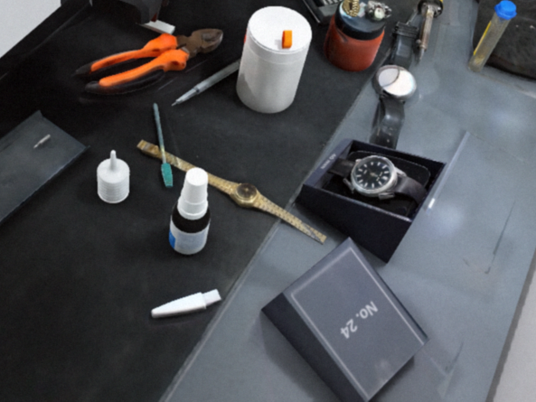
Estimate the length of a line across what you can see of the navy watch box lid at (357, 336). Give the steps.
Real size ≈ 11.0 cm
Opposite edges: (304, 272), (391, 377)
Apparent size = √((391 - 304)² + (377 - 272)²) = 136 px
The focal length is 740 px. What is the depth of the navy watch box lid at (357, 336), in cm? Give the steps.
Depth = focal length × real size / apparent size = 740 × 11.0 / 136 = 59.9 cm
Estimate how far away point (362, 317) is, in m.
0.619
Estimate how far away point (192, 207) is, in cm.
61.8
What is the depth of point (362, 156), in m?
0.732
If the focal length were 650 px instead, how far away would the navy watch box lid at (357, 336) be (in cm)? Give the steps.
Depth = focal length × real size / apparent size = 650 × 11.0 / 136 = 52.6 cm
